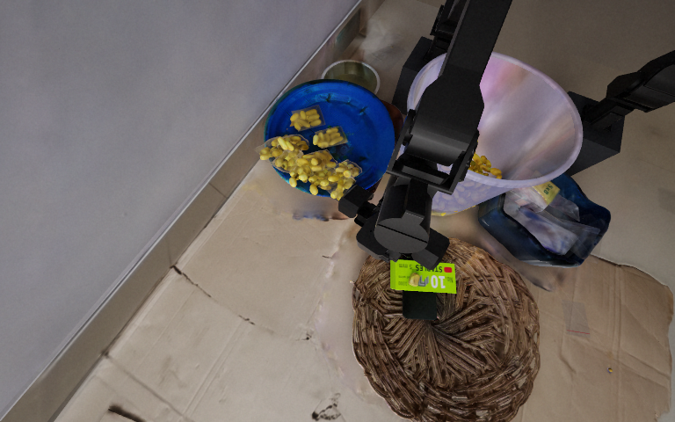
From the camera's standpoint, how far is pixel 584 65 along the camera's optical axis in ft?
2.756

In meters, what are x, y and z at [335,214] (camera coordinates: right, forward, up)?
(-0.006, 0.623, -0.011)

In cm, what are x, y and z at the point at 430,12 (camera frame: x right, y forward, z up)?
(38.4, 92.7, 82.1)

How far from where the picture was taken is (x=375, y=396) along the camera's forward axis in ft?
1.598

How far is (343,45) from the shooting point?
81.5cm

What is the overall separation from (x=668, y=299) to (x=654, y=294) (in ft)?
0.108

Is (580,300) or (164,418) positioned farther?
(580,300)

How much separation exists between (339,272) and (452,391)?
0.339 metres

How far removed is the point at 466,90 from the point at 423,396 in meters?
0.555

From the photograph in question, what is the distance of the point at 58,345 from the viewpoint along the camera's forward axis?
419mm

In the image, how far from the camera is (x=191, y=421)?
1.530ft

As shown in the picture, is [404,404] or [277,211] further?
[277,211]

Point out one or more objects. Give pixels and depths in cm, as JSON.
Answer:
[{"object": "round woven wicker mat", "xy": [464, 337], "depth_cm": 51.5}]

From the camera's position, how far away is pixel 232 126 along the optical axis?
0.541m

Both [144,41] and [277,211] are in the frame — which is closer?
[144,41]

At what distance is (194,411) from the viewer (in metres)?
0.472

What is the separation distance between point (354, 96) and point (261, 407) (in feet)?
2.591

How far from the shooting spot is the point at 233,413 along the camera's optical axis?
47.2cm
